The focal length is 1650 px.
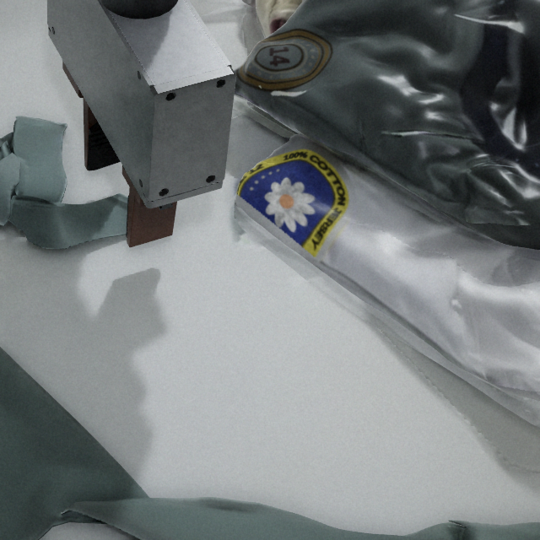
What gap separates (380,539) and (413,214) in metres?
0.222

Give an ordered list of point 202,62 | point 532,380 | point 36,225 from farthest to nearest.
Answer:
point 36,225, point 532,380, point 202,62

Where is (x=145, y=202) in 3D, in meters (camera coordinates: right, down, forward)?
(-0.064, -0.035, 0.851)

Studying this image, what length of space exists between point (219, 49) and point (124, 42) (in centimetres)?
4.7

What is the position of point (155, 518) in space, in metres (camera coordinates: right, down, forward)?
(-0.057, 0.123, 0.819)

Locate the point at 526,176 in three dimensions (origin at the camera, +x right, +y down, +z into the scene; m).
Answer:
(0.145, -0.053, 0.933)

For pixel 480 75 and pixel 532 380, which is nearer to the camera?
pixel 532 380

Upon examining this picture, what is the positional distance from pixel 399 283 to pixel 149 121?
195mm

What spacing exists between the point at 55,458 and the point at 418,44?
0.335 metres

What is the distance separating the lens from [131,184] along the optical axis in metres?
0.876

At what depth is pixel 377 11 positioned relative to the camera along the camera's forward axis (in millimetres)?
1002

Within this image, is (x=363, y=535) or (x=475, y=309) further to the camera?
(x=475, y=309)

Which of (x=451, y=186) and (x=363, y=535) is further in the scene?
(x=451, y=186)

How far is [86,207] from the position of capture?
96.6 cm

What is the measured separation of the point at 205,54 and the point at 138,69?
0.035 m

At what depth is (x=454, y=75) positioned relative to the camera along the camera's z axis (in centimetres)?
97.2

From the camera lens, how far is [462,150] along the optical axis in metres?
0.949

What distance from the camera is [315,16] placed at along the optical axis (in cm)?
101.1

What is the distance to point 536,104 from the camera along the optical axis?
96.4 centimetres

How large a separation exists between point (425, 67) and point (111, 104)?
21.3 centimetres

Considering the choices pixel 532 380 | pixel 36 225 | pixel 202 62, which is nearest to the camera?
pixel 202 62

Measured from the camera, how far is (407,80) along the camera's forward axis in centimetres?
97.4

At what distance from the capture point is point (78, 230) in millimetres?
946
